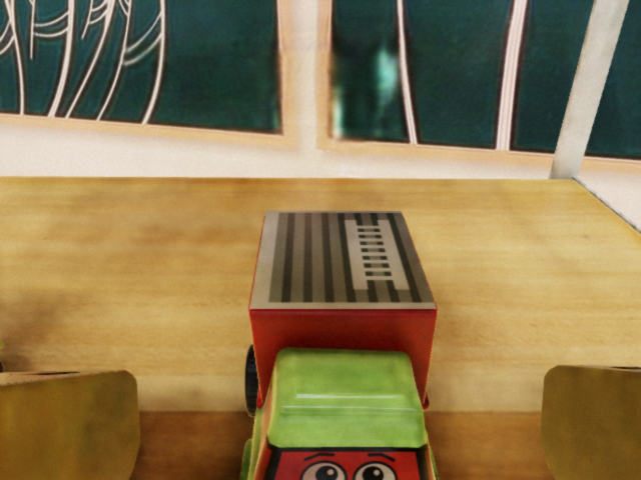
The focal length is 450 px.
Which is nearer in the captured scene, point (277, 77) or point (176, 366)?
point (176, 366)

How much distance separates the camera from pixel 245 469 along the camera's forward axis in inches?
2.57

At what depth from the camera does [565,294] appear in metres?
0.123

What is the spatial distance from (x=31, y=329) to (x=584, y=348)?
13.2 centimetres

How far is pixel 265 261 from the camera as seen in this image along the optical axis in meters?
0.070

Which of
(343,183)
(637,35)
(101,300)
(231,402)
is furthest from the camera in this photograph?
(637,35)

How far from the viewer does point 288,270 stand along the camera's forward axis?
0.068 metres

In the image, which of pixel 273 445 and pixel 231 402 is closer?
pixel 273 445

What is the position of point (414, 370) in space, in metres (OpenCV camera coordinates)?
(0.014, 0.019, 0.067)

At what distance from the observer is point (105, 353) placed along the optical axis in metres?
0.103

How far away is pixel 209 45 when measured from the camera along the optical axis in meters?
0.373

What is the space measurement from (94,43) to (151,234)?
32.5cm

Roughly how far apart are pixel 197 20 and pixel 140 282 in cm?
30.8

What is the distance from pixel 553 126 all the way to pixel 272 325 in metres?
0.363

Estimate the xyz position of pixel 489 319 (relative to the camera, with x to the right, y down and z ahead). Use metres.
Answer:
(0.043, 0.020, 0.114)

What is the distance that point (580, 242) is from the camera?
14.7cm

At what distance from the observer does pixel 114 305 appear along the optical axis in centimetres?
11.8
